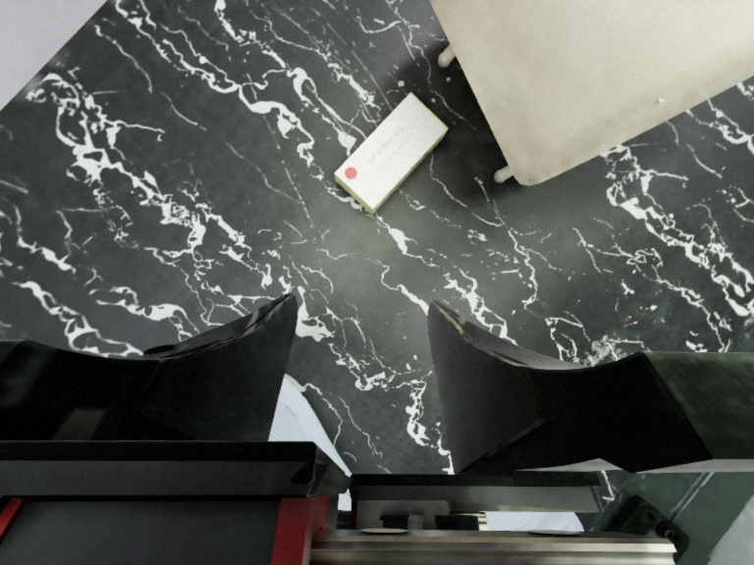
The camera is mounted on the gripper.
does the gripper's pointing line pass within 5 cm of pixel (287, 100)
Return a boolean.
false
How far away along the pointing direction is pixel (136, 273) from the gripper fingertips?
roughly 8.6 cm
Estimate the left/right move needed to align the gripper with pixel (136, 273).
left: 21.9 cm
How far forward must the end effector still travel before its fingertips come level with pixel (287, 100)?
roughly 22.6 cm
